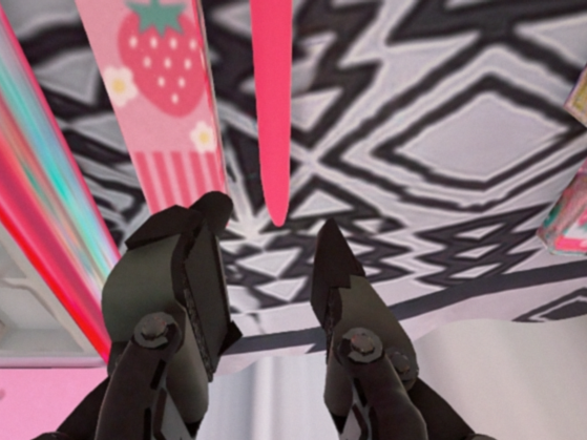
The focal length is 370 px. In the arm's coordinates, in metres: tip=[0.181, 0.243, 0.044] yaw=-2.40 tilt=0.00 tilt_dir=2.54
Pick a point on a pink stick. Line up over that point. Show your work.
Pink stick: pixel (266, 37)
Spot straight below the gripper: (273, 151)
Offset right in the image ≈ -0.002 m
Offset up in the image ≈ 0.048 m
Image right, in the arm's axes = (cos(yaw), sin(yaw)) = (cos(-2.40), sin(-2.40)) = (-0.737, -0.675)
Image up, in the arm's axes = (-sin(yaw), cos(yaw)) = (0.675, -0.737)
Move = offset right * image right + offset up * image up = -0.002 * (-0.737, -0.675) + 0.048 * (0.675, -0.737) = (0.034, -0.034) m
Target = tip + move = (0.181, 0.243) + (0.034, -0.034) = (0.215, 0.209) m
Length of the move = sqrt(0.034^2 + (-0.034)^2) = 0.048 m
Already lined up (within 0.02 m)? 0.048 >= 0.02, so no
